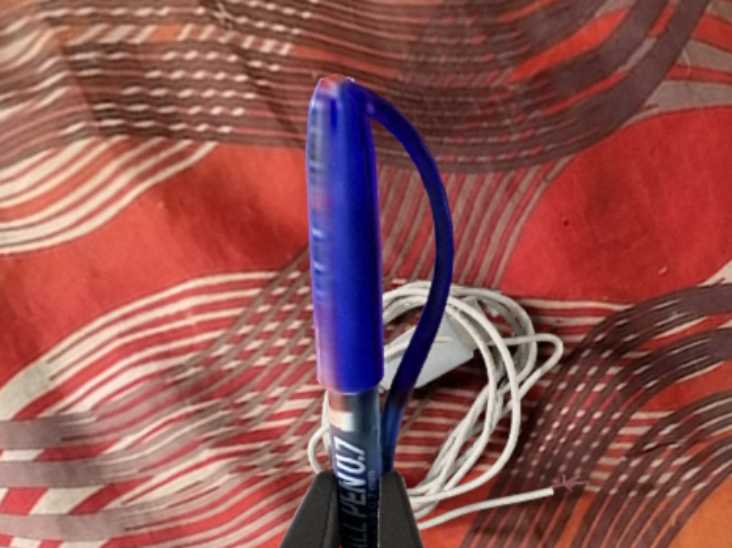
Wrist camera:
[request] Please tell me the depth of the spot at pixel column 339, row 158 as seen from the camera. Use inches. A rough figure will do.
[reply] 4 in.
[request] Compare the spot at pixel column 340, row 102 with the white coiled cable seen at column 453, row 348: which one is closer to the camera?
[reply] The spot at pixel column 340, row 102.
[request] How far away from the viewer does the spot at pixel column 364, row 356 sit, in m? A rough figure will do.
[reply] 0.10 m.
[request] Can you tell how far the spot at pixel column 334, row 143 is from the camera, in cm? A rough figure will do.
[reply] 9 cm.
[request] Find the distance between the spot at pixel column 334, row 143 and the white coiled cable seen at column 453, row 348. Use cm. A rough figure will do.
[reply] 11 cm.
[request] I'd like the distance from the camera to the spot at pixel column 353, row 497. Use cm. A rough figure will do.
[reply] 11 cm.
